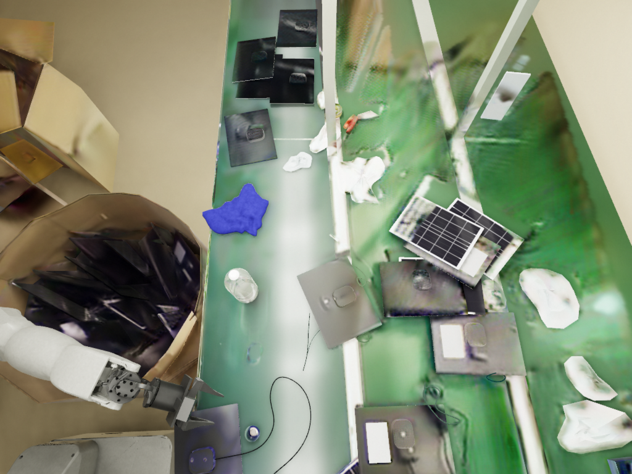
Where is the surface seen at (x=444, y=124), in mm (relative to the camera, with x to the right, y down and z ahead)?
(465, -409, 1256)

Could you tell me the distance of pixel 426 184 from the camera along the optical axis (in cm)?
116.6

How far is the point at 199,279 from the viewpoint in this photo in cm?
142.4

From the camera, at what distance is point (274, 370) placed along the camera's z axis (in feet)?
3.092

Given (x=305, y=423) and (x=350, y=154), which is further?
(x=350, y=154)

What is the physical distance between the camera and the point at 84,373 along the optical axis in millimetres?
731

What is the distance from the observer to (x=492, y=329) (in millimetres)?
963

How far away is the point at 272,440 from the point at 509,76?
126.6 centimetres

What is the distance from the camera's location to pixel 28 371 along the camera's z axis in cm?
77.3

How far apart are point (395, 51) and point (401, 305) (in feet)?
3.451

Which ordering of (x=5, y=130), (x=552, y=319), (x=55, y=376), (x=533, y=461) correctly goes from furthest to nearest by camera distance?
(x=5, y=130)
(x=552, y=319)
(x=533, y=461)
(x=55, y=376)

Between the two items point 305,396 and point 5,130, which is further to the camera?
point 5,130

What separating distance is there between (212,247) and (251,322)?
275 mm

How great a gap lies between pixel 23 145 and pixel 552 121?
2242 millimetres

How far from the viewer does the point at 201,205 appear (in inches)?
78.40

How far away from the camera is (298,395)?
0.915 m

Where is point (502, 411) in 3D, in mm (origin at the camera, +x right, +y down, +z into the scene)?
(479, 451, 892)
